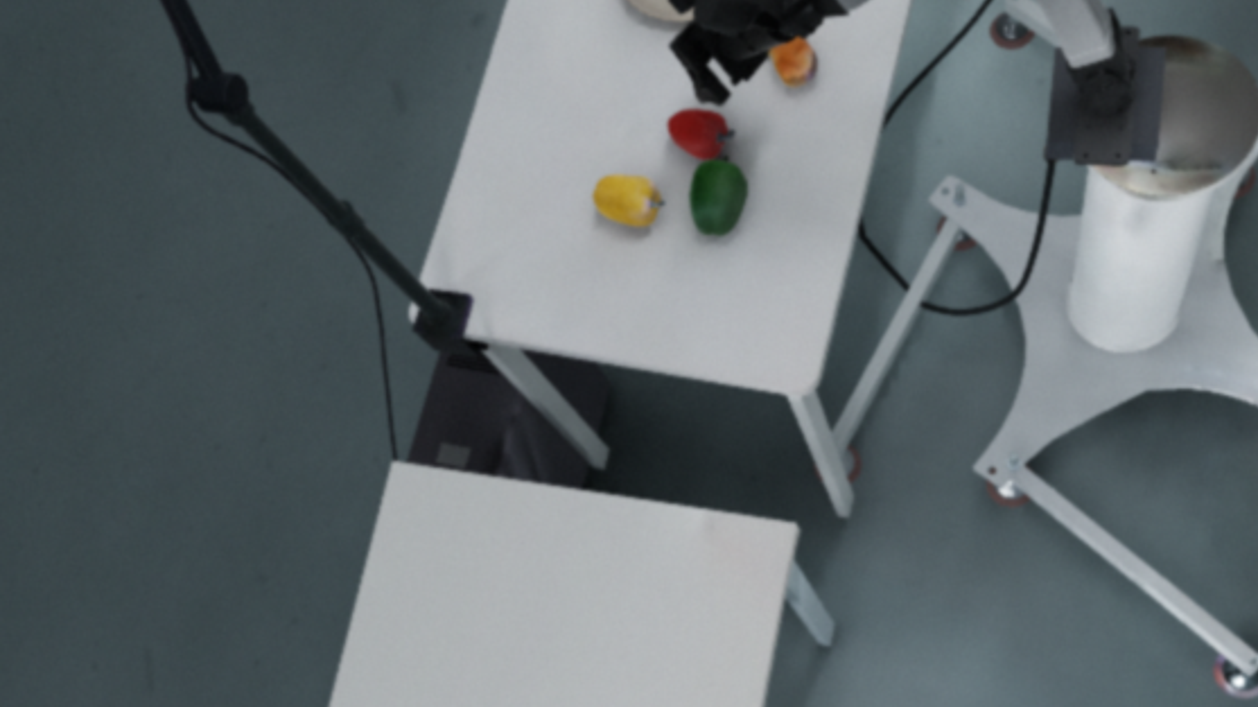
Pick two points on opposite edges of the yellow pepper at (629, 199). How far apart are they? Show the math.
Physical size ≈ 9.9 cm
Endpoints: (592, 196), (663, 203)
Size in pixels = √((663 - 592)² + (203 - 196)²) = 71 px
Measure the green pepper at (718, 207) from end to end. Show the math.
Physical size ≈ 9.7 cm
Endpoints: (718, 160), (718, 234)
Size in pixels = 234 - 160 = 74 px
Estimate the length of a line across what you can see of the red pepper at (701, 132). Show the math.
Physical size ≈ 8.0 cm
Endpoints: (679, 110), (720, 151)
Size in pixels = √((720 - 679)² + (151 - 110)²) = 58 px
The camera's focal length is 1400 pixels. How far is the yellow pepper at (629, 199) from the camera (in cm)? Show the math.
Distance = focal length × physical size / size in pixels = 1400 × 9.9 / 71 = 195.2 cm
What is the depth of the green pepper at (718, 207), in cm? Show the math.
Distance = focal length × physical size / size in pixels = 1400 × 9.7 / 74 = 183.5 cm
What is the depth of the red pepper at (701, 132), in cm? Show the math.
Distance = focal length × physical size / size in pixels = 1400 × 8.0 / 58 = 193.1 cm
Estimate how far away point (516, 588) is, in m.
1.936
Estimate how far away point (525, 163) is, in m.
2.025
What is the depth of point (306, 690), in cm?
279.1
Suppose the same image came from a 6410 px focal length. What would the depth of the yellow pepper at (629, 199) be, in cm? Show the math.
Distance = focal length × physical size / size in pixels = 6410 × 9.9 / 71 = 893.8 cm
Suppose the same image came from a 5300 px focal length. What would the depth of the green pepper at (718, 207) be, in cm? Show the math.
Distance = focal length × physical size / size in pixels = 5300 × 9.7 / 74 = 694.7 cm
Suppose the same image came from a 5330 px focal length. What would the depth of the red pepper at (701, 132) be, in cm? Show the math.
Distance = focal length × physical size / size in pixels = 5330 × 8.0 / 58 = 735.2 cm
